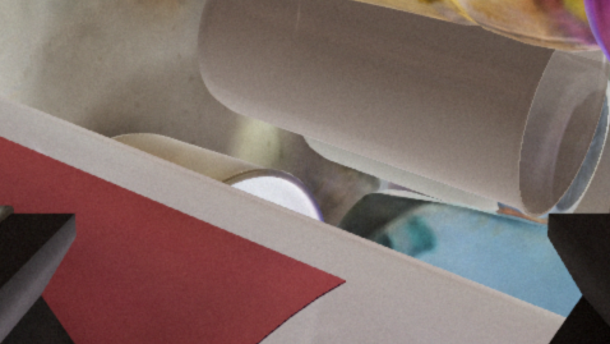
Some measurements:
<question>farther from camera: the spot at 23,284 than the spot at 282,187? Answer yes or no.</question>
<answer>No</answer>
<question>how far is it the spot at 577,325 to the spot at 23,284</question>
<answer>6.3 cm</answer>
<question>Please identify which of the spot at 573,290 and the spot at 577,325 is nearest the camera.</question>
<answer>The spot at 577,325</answer>
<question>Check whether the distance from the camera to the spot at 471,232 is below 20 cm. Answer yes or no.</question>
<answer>No</answer>
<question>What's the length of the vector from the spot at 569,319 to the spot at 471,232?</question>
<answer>27.6 cm</answer>
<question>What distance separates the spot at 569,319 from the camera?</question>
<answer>12.5 cm</answer>
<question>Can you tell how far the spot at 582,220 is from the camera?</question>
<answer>12.0 cm</answer>
